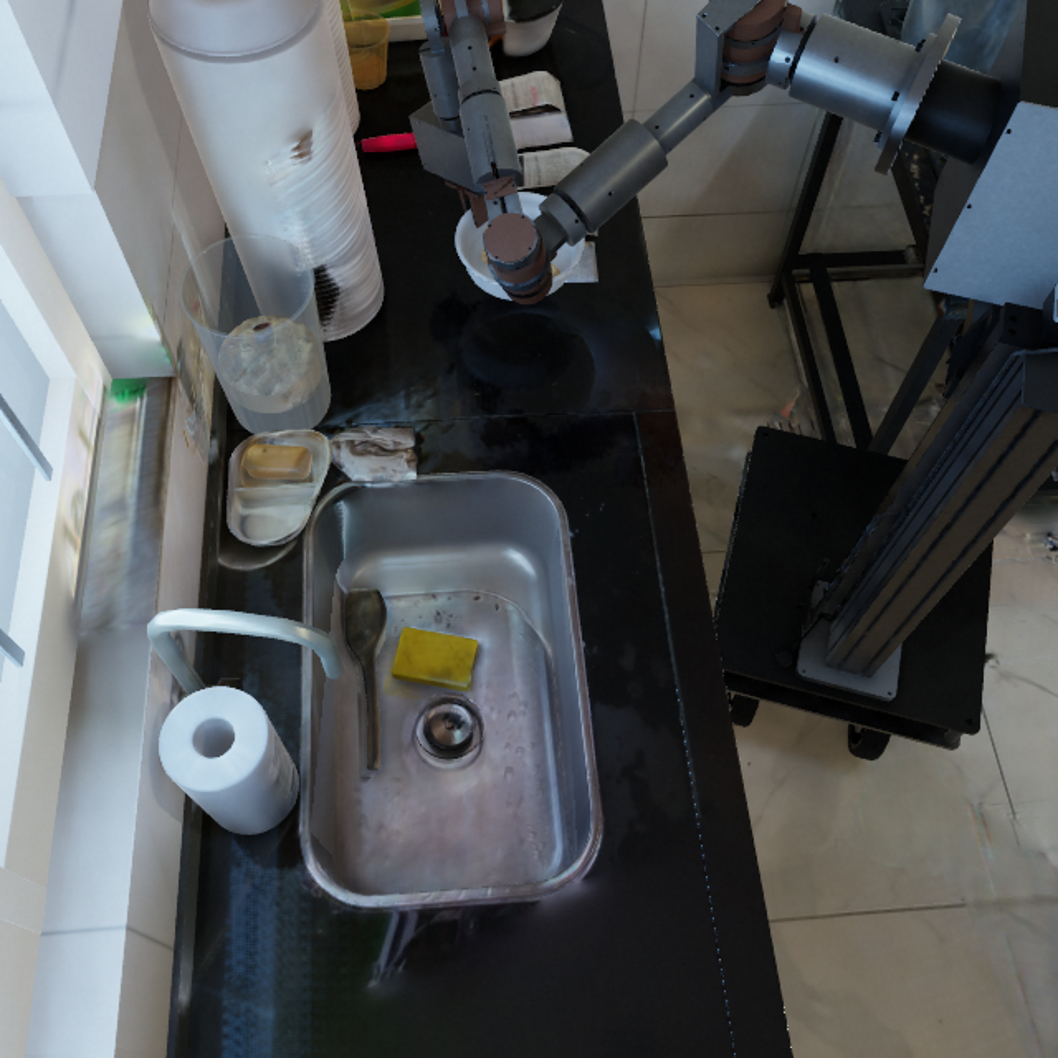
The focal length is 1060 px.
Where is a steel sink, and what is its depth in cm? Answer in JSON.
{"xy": [440, 541], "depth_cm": 157.2}
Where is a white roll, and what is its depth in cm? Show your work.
Location: (253, 784)
Opposite edges: (193, 799), (271, 721)
Size in pixels = √((271 − 193)² + (799 − 721)²) = 110 px
True size ≈ 10.5 cm
Distance = focal length × true size ÷ size in pixels = 1060 × 10.5 ÷ 110 = 101.2 cm
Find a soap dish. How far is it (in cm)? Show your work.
Location: (258, 509)
Opposite edges: (228, 486), (320, 486)
Size in pixels = 320 − 228 = 92 px
True size ≈ 12.0 cm
Distance = focal length × true size ÷ size in pixels = 1060 × 12.0 ÷ 92 = 138.3 cm
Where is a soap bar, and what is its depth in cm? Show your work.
Location: (300, 468)
Opposite edges: (246, 462), (312, 462)
Size in pixels = 312 − 246 = 66 px
True size ≈ 8.6 cm
Distance = focal length × true size ÷ size in pixels = 1060 × 8.6 ÷ 66 = 138.1 cm
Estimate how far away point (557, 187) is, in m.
1.286
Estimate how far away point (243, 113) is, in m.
1.163
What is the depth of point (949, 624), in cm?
189.8
